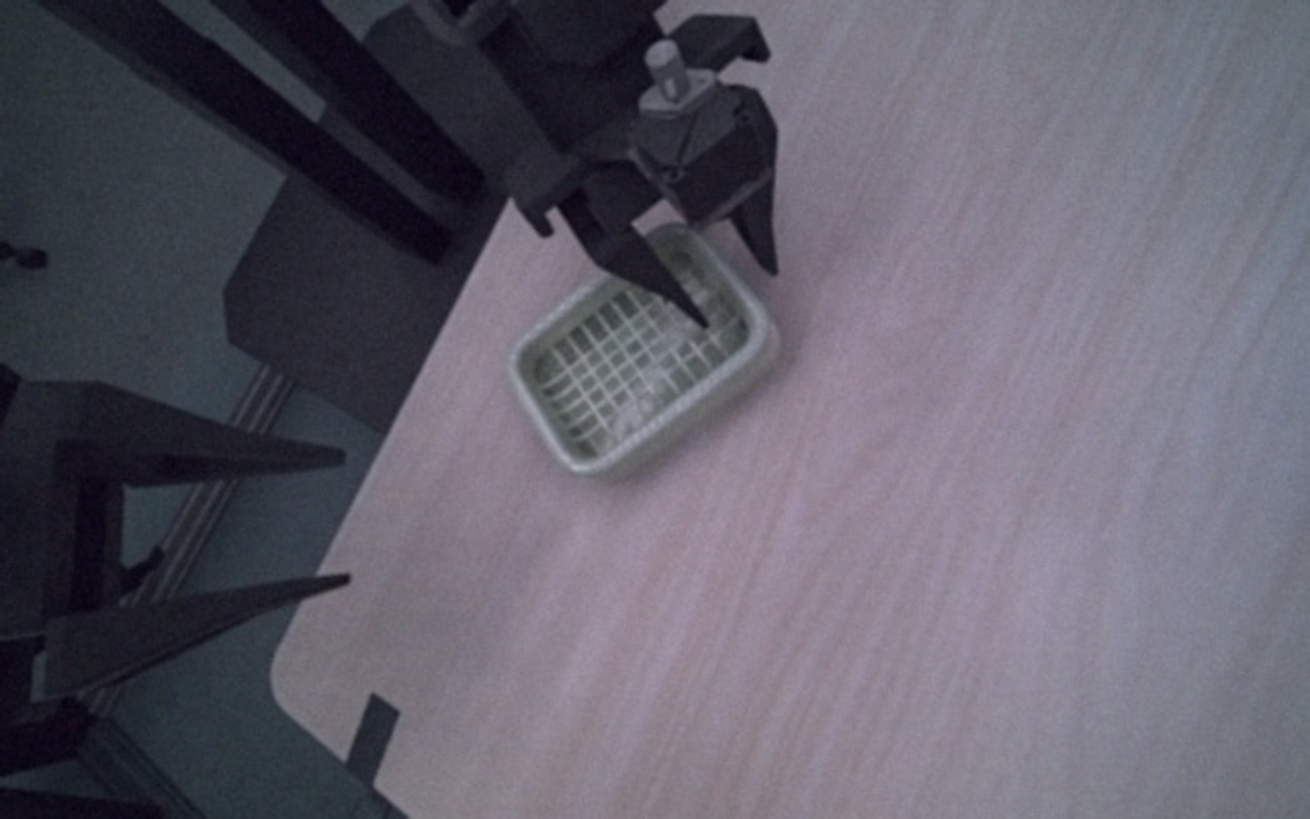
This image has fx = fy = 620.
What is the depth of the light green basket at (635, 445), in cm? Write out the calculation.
Real size ~ 12.0 cm
Edge pixels: (538, 431), (742, 278)
Size in pixels = sqrt((742 - 538)**2 + (431 - 278)**2) = 255 px
Distance from the camera = focal length * real size / size in pixels = 620 * 12.0 / 255 = 29.2 cm
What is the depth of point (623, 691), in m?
0.296
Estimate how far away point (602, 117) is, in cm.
21.0
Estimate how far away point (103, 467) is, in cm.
20.7
